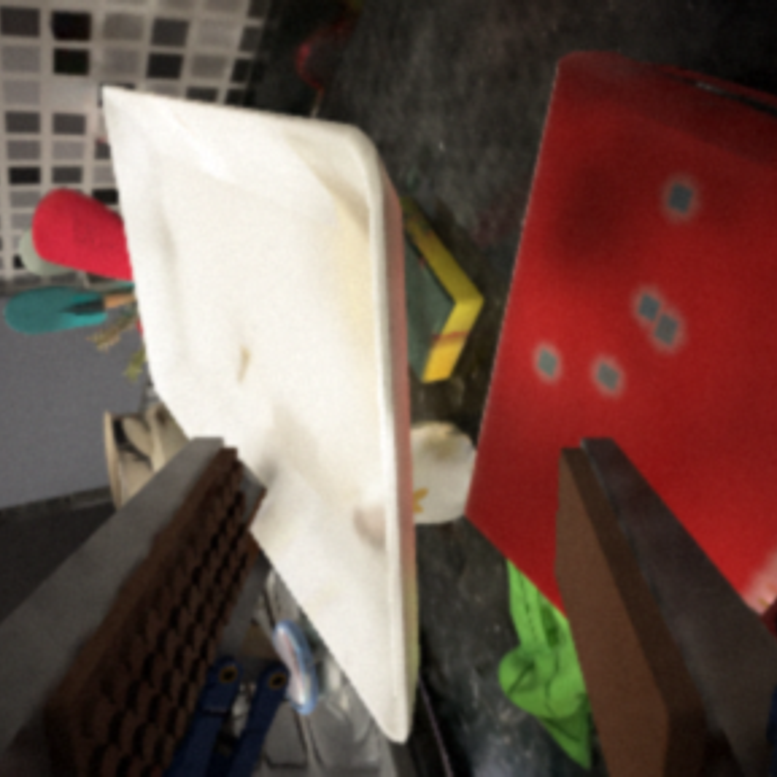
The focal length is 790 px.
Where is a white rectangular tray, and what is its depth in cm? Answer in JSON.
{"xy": [303, 408], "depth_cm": 21.9}
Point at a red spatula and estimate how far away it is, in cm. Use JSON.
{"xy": [68, 211], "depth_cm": 56.2}
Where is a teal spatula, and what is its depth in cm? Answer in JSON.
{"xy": [71, 314], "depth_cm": 65.2}
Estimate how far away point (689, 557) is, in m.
0.079
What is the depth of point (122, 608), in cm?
7.2
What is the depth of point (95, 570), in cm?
7.6
